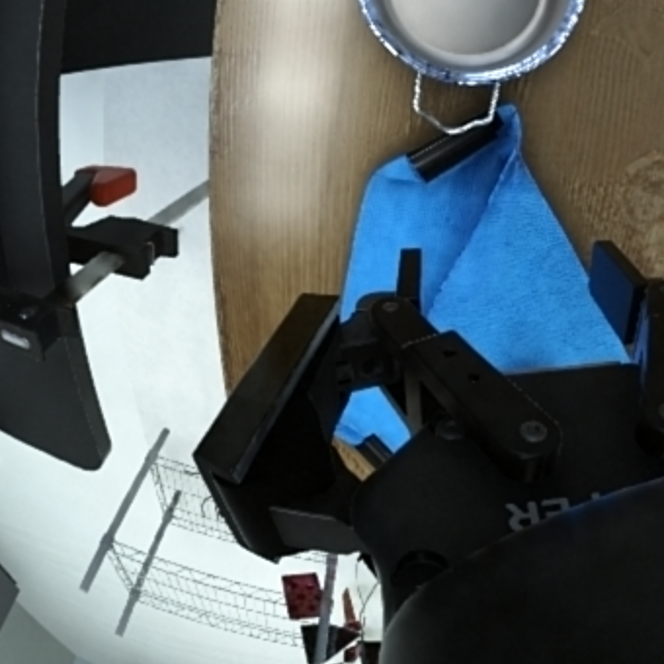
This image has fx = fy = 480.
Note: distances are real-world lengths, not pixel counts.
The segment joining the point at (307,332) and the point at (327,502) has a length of 4.0 centimetres.
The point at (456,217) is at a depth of 23.3 centimetres.
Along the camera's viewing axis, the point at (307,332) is 10.7 centimetres out.
